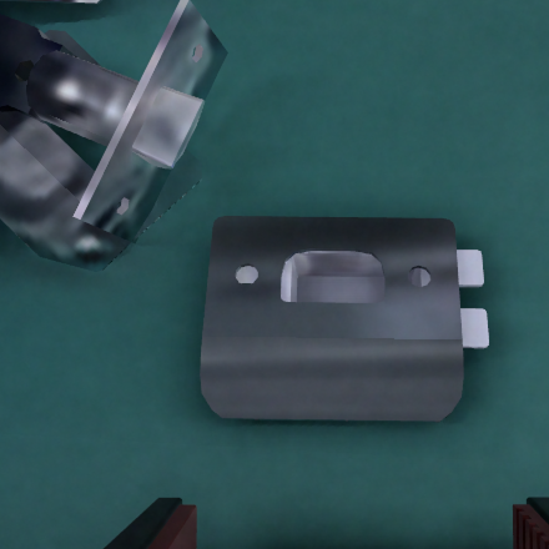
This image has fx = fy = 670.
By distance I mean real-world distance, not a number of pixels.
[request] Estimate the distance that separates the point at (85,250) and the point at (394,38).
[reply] 113 millimetres
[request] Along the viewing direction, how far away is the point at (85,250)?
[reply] 185 millimetres
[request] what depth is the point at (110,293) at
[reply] 182 millimetres
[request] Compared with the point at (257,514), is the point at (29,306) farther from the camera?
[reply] Yes
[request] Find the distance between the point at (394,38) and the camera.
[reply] 208 millimetres
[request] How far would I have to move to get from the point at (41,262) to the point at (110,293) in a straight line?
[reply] 22 millimetres
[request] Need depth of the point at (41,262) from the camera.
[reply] 187 millimetres
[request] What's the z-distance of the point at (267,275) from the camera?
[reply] 162 millimetres
